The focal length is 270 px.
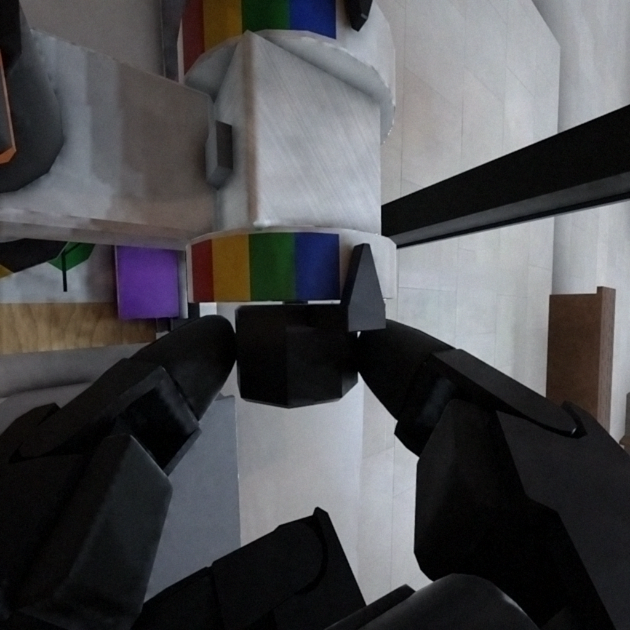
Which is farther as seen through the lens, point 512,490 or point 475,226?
point 475,226

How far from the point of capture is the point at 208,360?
3.05 inches

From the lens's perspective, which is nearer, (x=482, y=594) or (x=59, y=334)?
(x=482, y=594)

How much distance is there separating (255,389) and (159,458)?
2.9 cm

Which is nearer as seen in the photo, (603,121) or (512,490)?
(512,490)

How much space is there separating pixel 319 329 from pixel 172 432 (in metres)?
0.049

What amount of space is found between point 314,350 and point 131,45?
306mm

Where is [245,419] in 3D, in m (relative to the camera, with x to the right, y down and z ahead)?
(-0.071, 0.107, 0.280)

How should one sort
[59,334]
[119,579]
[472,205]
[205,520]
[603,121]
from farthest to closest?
[472,205]
[603,121]
[205,520]
[59,334]
[119,579]

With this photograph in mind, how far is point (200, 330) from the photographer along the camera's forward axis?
0.267 feet

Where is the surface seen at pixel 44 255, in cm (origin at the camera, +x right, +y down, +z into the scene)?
(-8.1, -1.8, 8.2)

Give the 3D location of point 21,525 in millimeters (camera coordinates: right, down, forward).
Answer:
(-41, 30, 38)

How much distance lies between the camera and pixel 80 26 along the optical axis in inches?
7.93

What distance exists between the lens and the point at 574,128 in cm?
22.9

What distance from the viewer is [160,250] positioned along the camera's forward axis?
141mm

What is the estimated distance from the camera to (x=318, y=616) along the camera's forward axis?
0.198 feet

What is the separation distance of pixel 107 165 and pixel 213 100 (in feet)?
0.112

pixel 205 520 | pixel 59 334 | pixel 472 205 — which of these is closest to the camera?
pixel 59 334

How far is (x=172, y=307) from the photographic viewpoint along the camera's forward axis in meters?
0.145

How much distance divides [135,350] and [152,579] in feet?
0.500

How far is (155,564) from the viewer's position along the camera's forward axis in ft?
0.451

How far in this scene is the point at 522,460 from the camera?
0.124ft

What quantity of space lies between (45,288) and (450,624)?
172 mm
